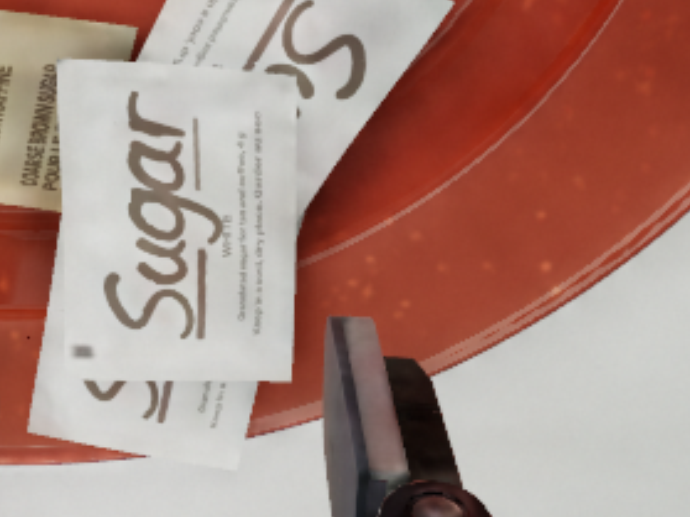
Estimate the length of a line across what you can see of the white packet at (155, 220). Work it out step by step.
Actual size ~ 4.0 cm
Edges: (61, 220), (296, 220)
Size in the image = 296 - 61 = 235 px
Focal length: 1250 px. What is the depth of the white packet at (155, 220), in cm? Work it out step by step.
Distance = focal length * actual size / size in the image = 1250 * 4.0 / 235 = 21.3 cm
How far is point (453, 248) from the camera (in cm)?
22.0
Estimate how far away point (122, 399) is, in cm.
23.4
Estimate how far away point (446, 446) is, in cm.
15.2
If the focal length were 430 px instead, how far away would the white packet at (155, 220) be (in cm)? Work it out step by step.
Distance = focal length * actual size / size in the image = 430 * 4.0 / 235 = 7.3 cm
